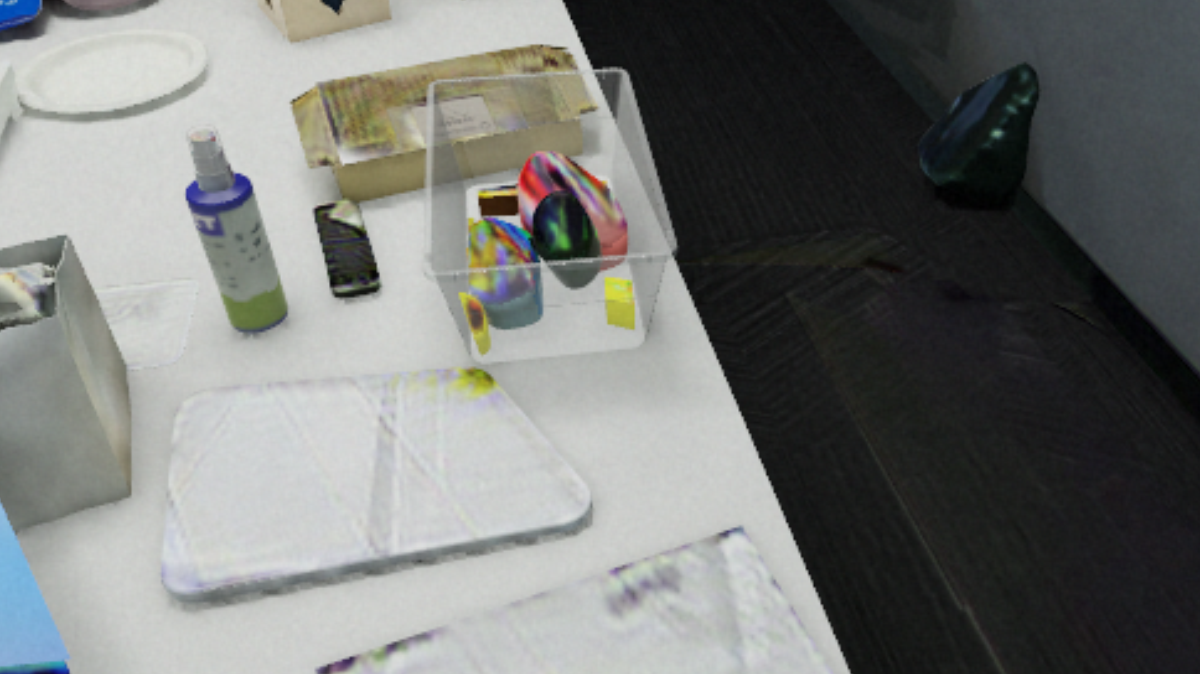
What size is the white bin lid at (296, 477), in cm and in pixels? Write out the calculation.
True span: about 27.3 cm
Opposite edges: (166, 503), (538, 430)
Span in the image = sqrt((538 - 166)^2 + (503 - 430)^2) = 379 px
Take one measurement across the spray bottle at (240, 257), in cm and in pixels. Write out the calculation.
True span: about 19.1 cm
Opposite edges: (196, 124), (265, 330)
Span in the image = sqrt((265 - 196)^2 + (330 - 124)^2) = 217 px
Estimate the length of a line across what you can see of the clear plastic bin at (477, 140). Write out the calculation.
True span: about 20.1 cm
Opposite edges: (424, 224), (666, 208)
Span in the image = sqrt((666 - 424)^2 + (224 - 208)^2) = 243 px
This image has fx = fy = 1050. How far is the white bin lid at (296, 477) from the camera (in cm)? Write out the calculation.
Distance = focal length * true span / span in the image = 1050 * 27.3 / 379 = 75.6 cm
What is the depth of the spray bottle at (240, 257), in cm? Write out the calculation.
Distance = focal length * true span / span in the image = 1050 * 19.1 / 217 = 92.4 cm
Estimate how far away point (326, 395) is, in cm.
84.8
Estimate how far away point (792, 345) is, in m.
2.034
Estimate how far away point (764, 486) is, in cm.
79.5
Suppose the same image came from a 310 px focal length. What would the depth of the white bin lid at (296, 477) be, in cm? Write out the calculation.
Distance = focal length * true span / span in the image = 310 * 27.3 / 379 = 22.3 cm
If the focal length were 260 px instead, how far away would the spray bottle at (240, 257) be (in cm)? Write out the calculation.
Distance = focal length * true span / span in the image = 260 * 19.1 / 217 = 22.9 cm
